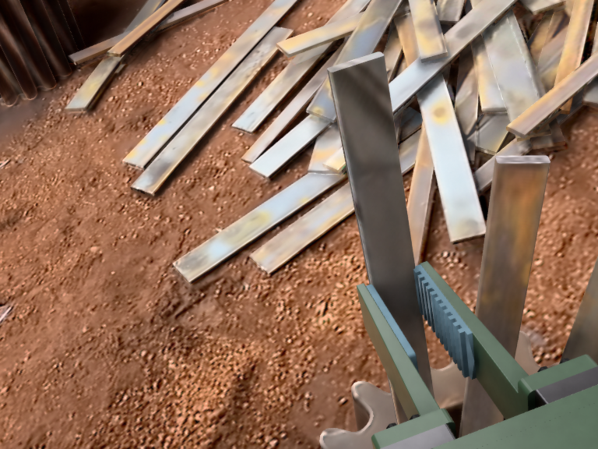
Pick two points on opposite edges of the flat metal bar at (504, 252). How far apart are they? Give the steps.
Physical size ≈ 2.2 cm
Edges: (483, 249), (533, 258)
Size in the image = sqrt((533 - 483)^2 + (258 - 249)^2) = 51 px
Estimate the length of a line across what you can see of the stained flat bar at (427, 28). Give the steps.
Physical size ≈ 2.9 cm
Edges: (415, 31), (440, 26)
Size in the image = sqrt((440 - 415)^2 + (31 - 26)^2) = 25 px
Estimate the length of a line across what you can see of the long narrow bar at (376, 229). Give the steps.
Physical size ≈ 2.1 cm
Edges: (359, 232), (409, 224)
Size in the image = sqrt((409 - 359)^2 + (232 - 224)^2) = 51 px
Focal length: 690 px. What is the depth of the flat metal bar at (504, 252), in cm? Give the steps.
Distance = focal length * physical size / size in the image = 690 * 2.2 / 51 = 29.8 cm
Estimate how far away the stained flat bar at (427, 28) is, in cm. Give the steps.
Distance = focal length * physical size / size in the image = 690 * 2.9 / 25 = 80.0 cm
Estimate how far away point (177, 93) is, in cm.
84.5
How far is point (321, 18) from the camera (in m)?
0.902
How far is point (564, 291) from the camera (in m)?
0.572
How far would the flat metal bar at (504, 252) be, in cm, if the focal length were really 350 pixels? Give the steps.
Distance = focal length * physical size / size in the image = 350 * 2.2 / 51 = 15.1 cm
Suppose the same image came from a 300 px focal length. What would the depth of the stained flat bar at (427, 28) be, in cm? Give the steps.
Distance = focal length * physical size / size in the image = 300 * 2.9 / 25 = 34.8 cm
